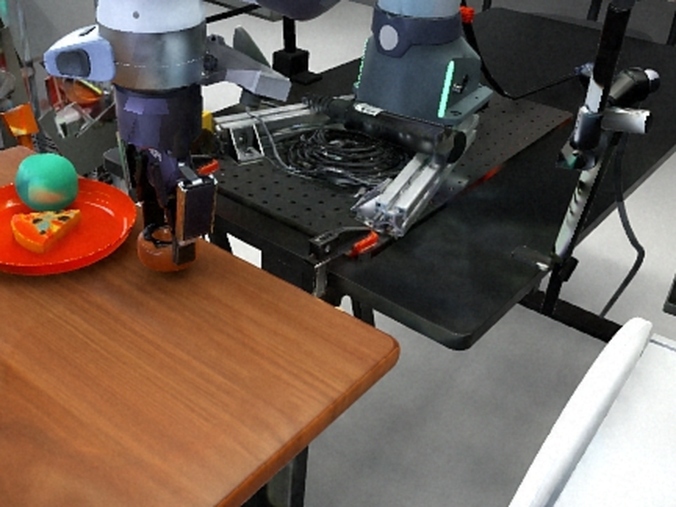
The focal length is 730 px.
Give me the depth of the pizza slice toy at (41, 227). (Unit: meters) 0.735
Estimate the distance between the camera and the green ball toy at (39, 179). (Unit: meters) 0.757
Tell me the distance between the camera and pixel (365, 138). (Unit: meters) 1.056
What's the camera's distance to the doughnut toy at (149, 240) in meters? 0.695
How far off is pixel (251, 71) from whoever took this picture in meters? 0.622
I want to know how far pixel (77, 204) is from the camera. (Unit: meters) 0.816
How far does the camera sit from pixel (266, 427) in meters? 0.560
